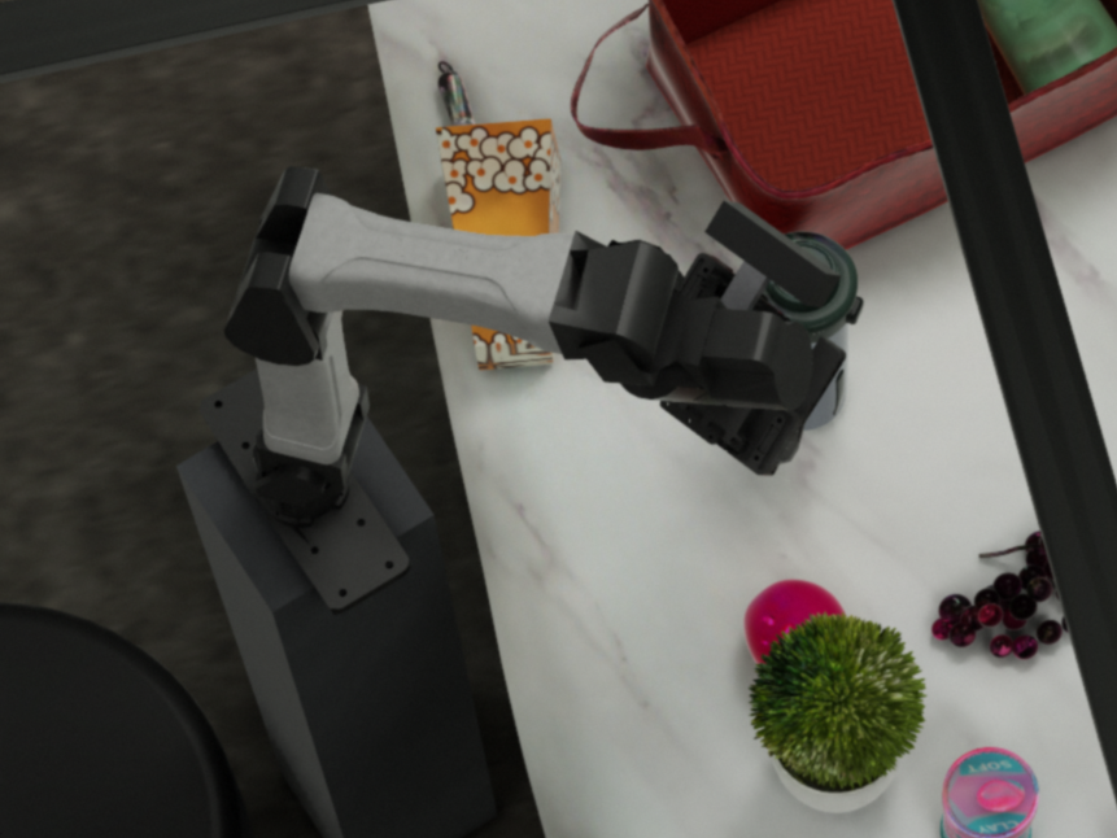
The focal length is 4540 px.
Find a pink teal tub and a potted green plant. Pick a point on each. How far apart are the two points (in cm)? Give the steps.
Pink teal tub: pixel (1000, 834), depth: about 315.8 cm
Potted green plant: pixel (859, 733), depth: about 306.1 cm
Offset in the image plane: about 12.8 cm
Depth offset = 315.8 - 306.1 = 9.7 cm
Straight-line distance = sqrt(offset in the image plane^2 + depth offset^2) = sqrt(12.8^2 + 9.7^2) = 16.1 cm
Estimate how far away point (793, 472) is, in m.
3.365
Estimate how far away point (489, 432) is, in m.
3.392
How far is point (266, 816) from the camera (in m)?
4.031
